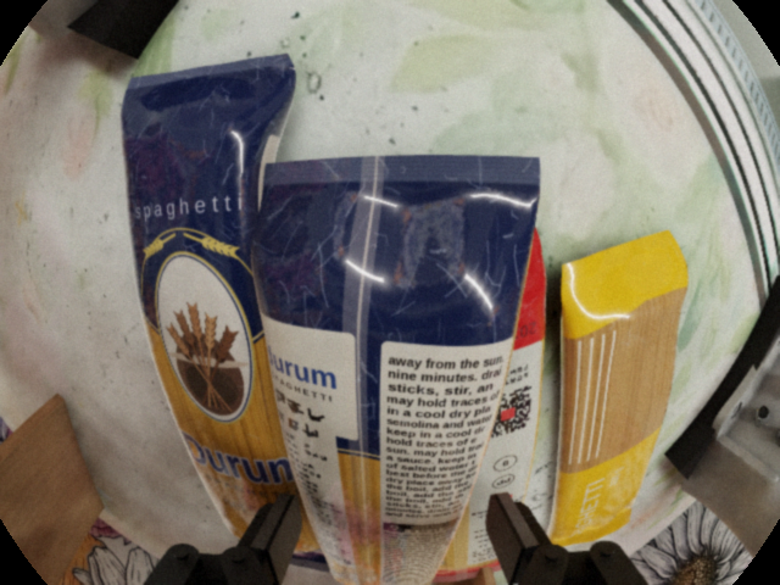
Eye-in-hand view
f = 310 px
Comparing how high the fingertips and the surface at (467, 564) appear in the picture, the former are higher.
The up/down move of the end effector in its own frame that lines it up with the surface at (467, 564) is 11.3 cm down.
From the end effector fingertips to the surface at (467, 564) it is 13.9 cm.
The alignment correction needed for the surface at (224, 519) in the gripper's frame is 10.1 cm left and 4.3 cm down.
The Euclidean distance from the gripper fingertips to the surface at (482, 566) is 15.4 cm.
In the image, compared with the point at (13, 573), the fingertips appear higher.
